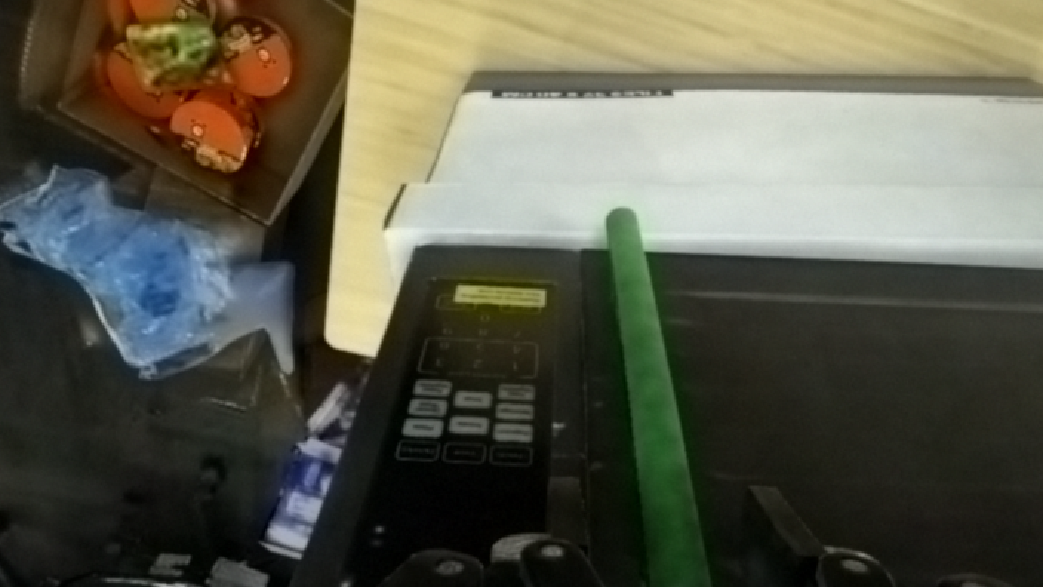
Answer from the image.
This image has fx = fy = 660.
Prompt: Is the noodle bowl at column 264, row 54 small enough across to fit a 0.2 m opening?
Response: yes

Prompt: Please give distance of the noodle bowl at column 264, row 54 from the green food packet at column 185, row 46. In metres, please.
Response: It comes to 0.136 m.

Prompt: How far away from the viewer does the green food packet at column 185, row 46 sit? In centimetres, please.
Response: Roughly 122.0 cm.

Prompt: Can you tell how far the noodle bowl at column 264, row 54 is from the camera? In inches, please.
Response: Roughly 49.0 in.

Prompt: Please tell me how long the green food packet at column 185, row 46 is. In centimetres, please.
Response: My estimate is 17.2 cm.

